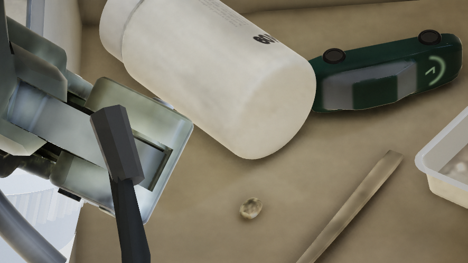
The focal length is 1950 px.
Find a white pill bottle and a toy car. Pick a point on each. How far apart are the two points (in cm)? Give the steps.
White pill bottle: pixel (261, 88), depth ≈ 81.8 cm
Toy car: pixel (378, 83), depth ≈ 84.9 cm
Gap in the image plane ≈ 5.2 cm
Depth gap = 84.9 − 81.8 = 3.1 cm
Straight-line distance = √(gap in the image plane² + depth gap²) = √(5.2² + 3.1²) = 6.1 cm
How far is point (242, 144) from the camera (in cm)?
83.0
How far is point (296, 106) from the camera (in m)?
0.841
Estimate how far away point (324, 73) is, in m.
0.848
